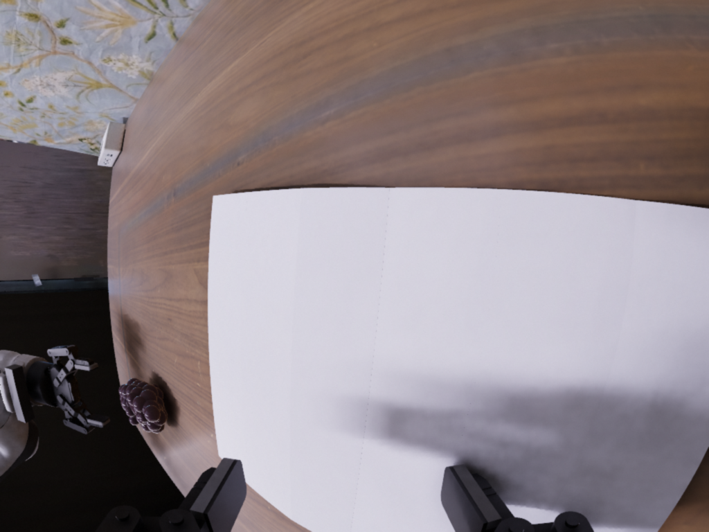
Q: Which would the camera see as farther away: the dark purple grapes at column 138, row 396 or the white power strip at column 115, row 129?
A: the white power strip
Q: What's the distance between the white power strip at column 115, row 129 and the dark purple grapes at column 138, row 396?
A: 23.9 inches
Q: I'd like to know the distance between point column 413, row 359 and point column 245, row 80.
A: 8.9 inches
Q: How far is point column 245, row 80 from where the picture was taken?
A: 8.2 inches
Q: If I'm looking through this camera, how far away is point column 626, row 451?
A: 2.6 inches
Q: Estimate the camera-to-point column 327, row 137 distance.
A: 6.0 inches
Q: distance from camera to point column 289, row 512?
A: 6.7 inches
